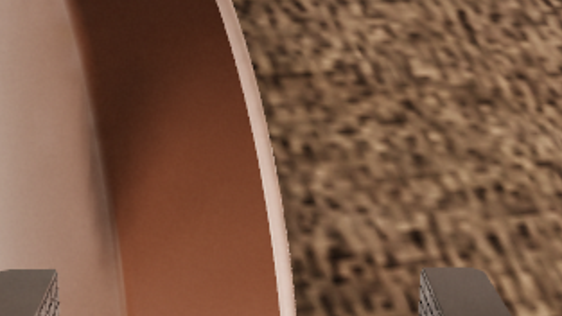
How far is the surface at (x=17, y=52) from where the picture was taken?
Roughly 21.6 centimeters from the viewpoint.
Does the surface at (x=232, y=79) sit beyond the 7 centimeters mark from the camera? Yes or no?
yes
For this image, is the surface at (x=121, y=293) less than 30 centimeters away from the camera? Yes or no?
yes
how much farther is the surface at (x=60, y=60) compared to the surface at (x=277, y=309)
Something like 2.5 centimeters.
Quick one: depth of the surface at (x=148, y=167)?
Roughly 15.4 centimeters.
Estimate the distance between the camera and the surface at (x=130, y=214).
It's about 15.2 centimeters away.
